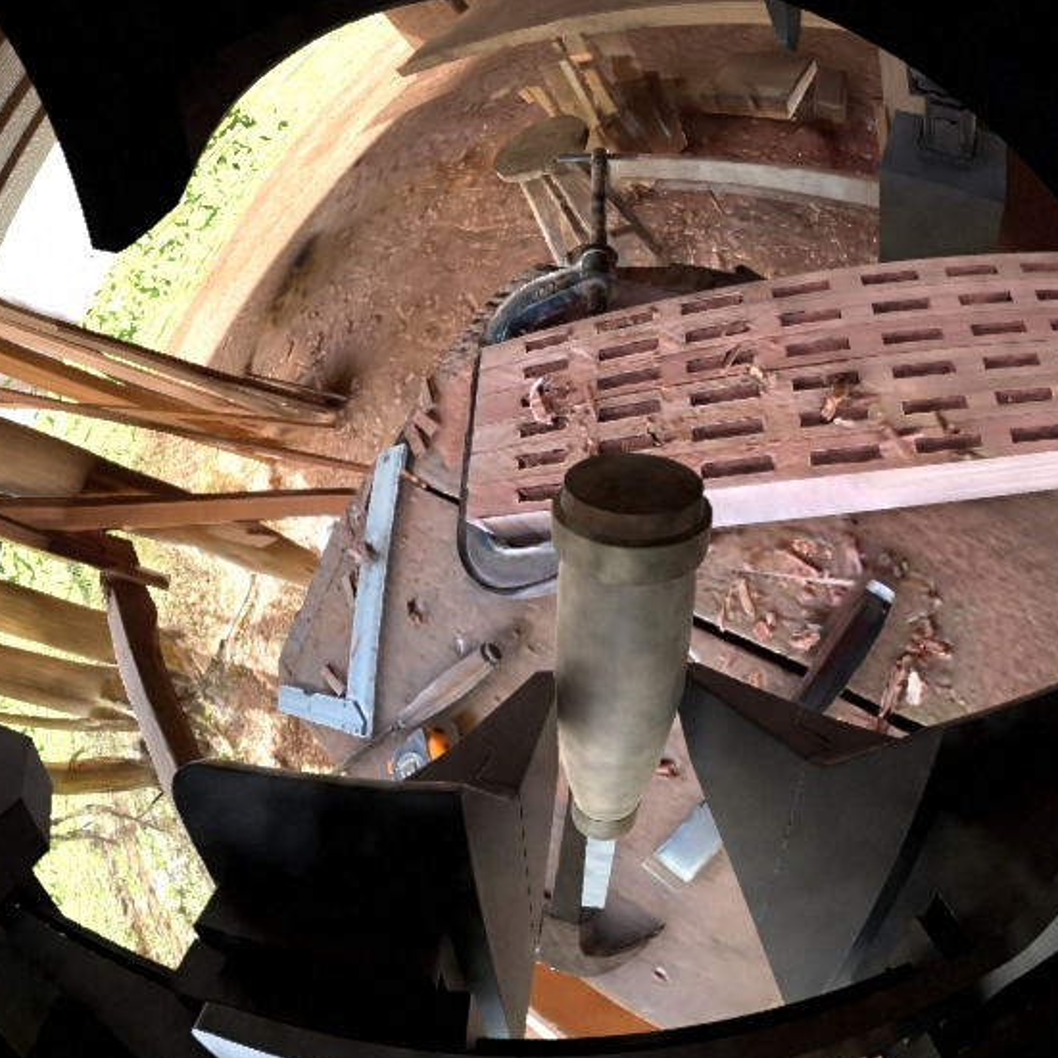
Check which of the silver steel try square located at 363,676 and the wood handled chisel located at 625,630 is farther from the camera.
silver steel try square
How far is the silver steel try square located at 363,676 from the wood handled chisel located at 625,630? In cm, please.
46.4
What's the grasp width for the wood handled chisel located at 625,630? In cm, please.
2.5
